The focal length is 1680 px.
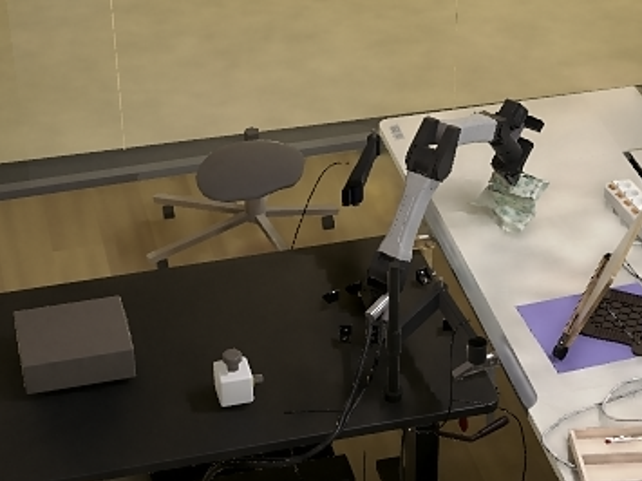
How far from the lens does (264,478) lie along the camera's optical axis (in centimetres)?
383.0

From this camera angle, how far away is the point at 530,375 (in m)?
3.721

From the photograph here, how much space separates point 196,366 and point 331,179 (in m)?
2.100

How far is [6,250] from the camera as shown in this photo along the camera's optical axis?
17.834 feet

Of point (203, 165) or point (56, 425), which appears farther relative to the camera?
point (203, 165)

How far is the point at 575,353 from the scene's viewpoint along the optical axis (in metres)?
3.780

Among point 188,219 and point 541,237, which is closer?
point 541,237

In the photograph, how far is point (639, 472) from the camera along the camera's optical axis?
344.0cm

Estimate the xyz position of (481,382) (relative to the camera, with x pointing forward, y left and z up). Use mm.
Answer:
(3672, -351, -309)

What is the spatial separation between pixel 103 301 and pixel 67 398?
10.09 inches

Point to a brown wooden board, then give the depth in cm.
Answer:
(608, 313), 388.6 cm

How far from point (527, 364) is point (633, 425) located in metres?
0.316

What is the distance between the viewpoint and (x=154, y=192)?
570.8 centimetres

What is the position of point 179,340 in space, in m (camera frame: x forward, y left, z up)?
(3.816, 0.320, -0.227)

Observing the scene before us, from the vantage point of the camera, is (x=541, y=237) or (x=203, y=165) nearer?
(x=541, y=237)

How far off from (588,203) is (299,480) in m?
1.078

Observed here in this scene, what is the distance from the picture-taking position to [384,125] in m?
4.633

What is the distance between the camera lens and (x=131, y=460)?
347.6cm
